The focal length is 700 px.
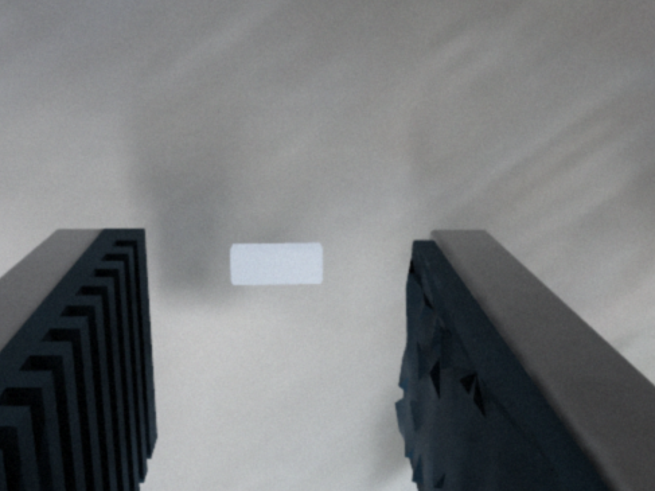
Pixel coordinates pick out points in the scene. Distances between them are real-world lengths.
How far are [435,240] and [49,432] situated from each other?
0.137 feet

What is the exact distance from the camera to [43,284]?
5.5cm

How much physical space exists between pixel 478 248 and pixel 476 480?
0.025 meters

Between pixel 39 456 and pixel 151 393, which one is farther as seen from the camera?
pixel 151 393

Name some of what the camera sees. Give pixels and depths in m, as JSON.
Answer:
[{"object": "small white connector housing", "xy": [252, 258], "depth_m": 0.091}]

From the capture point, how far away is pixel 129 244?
0.066m

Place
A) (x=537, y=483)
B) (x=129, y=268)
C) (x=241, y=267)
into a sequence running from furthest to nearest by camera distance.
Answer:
1. (x=241, y=267)
2. (x=129, y=268)
3. (x=537, y=483)

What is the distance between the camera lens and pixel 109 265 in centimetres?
5.9

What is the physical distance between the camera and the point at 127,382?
6.1 centimetres

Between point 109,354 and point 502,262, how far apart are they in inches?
1.35

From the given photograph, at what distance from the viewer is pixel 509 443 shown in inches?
1.59

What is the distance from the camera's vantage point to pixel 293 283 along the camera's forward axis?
9.2cm

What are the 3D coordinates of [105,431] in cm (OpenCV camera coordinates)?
(-1.7, 1.4, 5.4)

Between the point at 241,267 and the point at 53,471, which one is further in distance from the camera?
the point at 241,267

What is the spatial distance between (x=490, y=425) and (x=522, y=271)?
20mm

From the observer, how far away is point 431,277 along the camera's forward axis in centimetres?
6.3

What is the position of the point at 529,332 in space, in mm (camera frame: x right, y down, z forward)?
(14, 6, 48)

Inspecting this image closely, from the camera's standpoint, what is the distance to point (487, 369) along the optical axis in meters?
0.046
